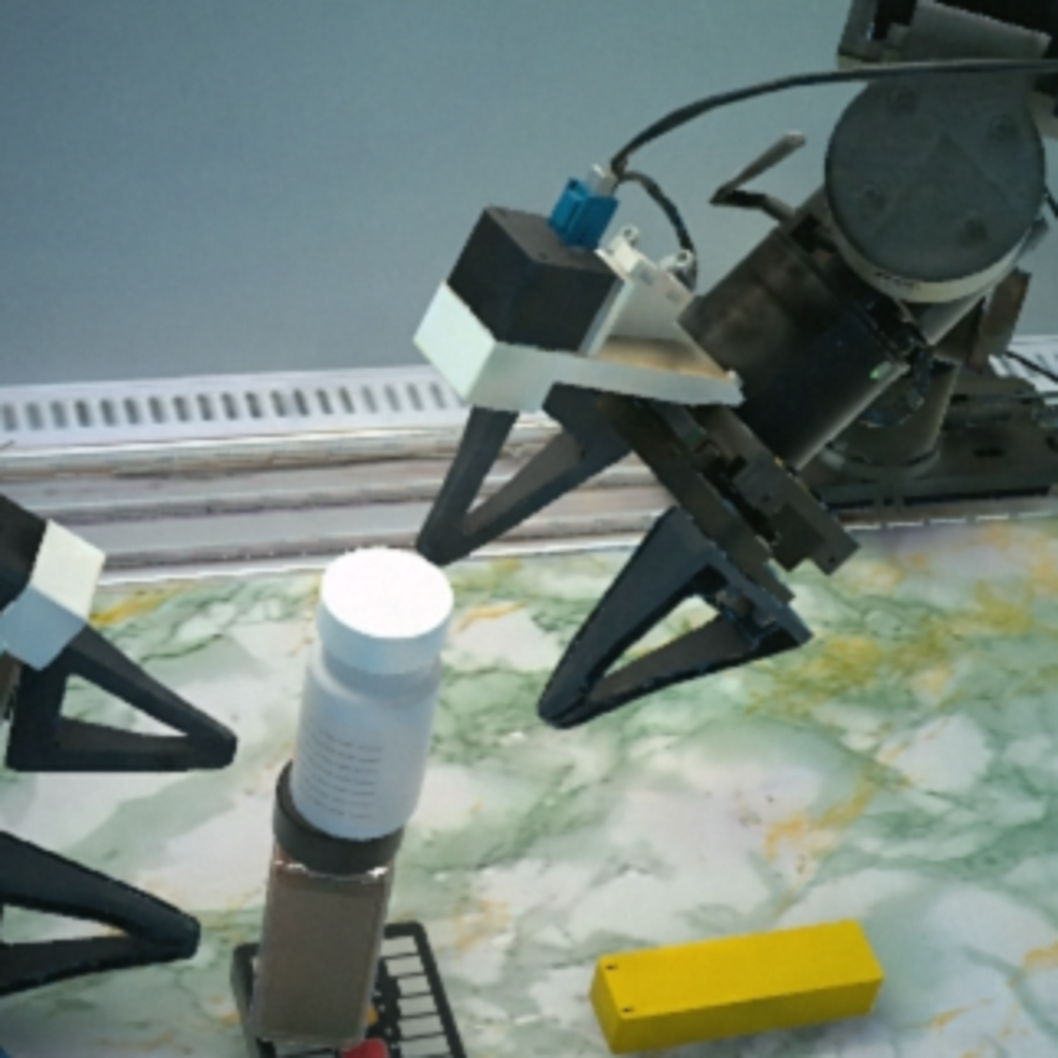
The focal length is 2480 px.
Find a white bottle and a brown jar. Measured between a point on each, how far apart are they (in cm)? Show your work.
White bottle: at (353, 737), depth ≈ 74.4 cm
Brown jar: at (297, 934), depth ≈ 80.4 cm
Offset in the image plane ≈ 7.4 cm
Depth offset = 80.4 − 74.4 = 6.0 cm
Total distance = √(offset in the image plane² + depth offset²) = √(7.4² + 6.0²) = 9.5 cm
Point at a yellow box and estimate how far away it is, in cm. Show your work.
Position in the image: (803, 964)
Opposite edges: (591, 1008), (876, 964)
Size in pixels = √((876 − 591)² + (1008 − 964)²) = 288 px
Actual size ≈ 10.7 cm
Depth = focal length × actual size ÷ size in pixels = 2480 × 10.7 ÷ 288 = 92.1 cm
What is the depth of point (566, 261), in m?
0.651
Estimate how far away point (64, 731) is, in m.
0.833
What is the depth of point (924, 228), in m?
0.635
